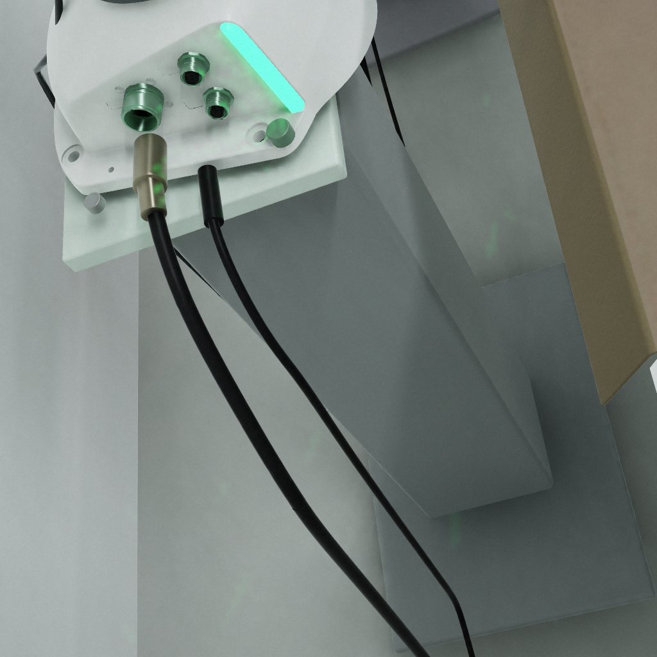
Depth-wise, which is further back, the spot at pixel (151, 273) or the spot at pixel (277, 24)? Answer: The more distant is the spot at pixel (151, 273).
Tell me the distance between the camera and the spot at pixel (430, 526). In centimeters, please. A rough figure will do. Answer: Depth: 117 centimeters.
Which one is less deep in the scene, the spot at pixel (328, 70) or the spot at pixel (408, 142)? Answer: The spot at pixel (328, 70) is closer.
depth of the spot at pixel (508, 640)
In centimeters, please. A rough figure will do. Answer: About 110 centimeters.
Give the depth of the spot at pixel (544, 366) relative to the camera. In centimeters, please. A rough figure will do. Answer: About 121 centimeters.
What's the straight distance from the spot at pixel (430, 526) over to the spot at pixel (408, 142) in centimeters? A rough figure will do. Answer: Best guess: 54 centimeters.
